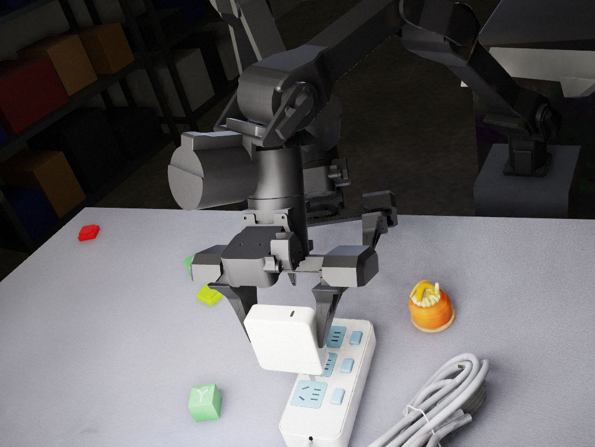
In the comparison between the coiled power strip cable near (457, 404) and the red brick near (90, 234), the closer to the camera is the coiled power strip cable.
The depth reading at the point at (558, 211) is 891 millimetres.
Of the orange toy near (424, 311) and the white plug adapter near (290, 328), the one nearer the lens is the white plug adapter.
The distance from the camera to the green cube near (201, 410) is 665 millimetres.
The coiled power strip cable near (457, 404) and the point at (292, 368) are 168 millimetres apart.
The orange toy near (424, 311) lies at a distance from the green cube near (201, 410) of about 284 millimetres.
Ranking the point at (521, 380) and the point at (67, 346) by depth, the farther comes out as the point at (67, 346).
